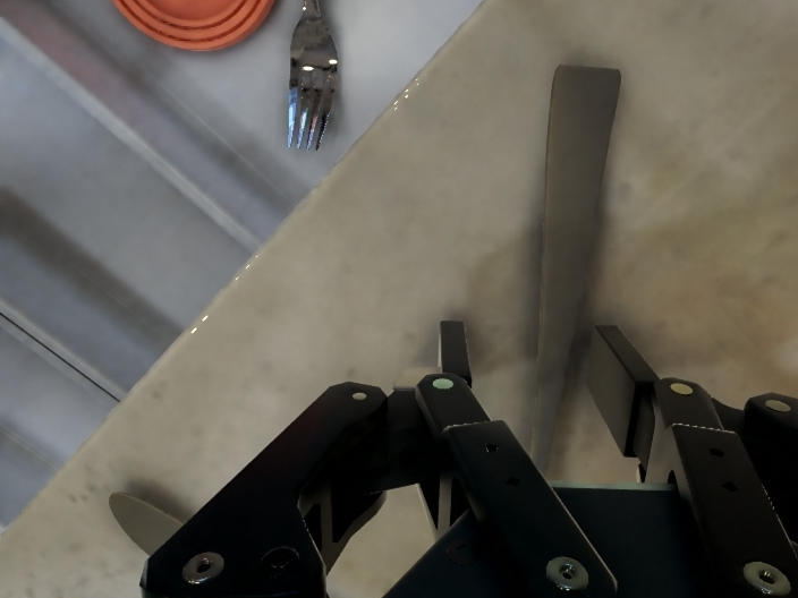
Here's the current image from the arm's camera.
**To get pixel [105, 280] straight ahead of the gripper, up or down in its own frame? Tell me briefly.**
You'd move down.

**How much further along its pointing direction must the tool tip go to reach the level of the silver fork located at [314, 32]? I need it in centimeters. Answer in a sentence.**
The approach depth from the fingertips to the silver fork located at [314, 32] is about 15.5 centimeters.

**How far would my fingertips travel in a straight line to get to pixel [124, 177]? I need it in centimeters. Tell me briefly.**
Measured from the fingertips, pixel [124, 177] is 26.4 centimeters away.

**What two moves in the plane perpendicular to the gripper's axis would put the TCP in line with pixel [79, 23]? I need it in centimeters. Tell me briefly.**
It's 21.4 centimeters to the left and 11.2 centimeters up.

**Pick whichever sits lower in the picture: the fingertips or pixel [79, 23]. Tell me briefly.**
In the picture, the fingertips appear lower than pixel [79, 23].

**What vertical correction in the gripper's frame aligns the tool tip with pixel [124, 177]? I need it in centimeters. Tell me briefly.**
It's 3.2 centimeters up.

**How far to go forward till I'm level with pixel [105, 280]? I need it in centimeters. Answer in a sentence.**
Along the tool axis, pixel [105, 280] sits beyond the tool tip by 16.3 centimeters.

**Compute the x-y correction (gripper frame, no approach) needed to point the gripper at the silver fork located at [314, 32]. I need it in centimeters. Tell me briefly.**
It's 8.9 centimeters to the left and 10.7 centimeters up.

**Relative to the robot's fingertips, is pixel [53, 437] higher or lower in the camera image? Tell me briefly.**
Pixel [53, 437] is lower in the camera image.

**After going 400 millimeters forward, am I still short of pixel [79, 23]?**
no

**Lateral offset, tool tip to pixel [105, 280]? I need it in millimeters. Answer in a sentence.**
With respect to the gripper tips, the lateral displacement of pixel [105, 280] is 227 millimeters to the left.

